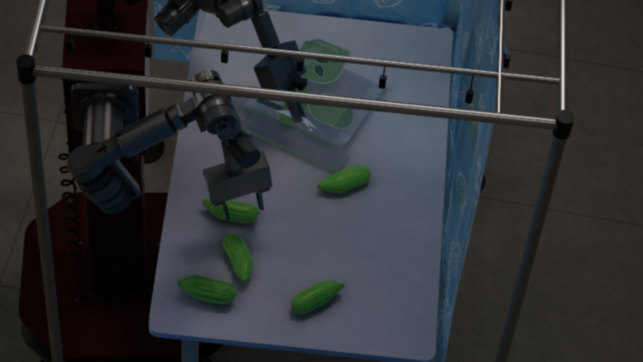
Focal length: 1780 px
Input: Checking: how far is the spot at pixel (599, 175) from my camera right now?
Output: It's 529 cm away.
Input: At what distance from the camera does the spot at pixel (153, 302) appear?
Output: About 404 cm from the camera.
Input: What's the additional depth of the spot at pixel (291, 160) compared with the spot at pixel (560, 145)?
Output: Something like 116 cm.
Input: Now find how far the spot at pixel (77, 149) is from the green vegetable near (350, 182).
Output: I get 81 cm.
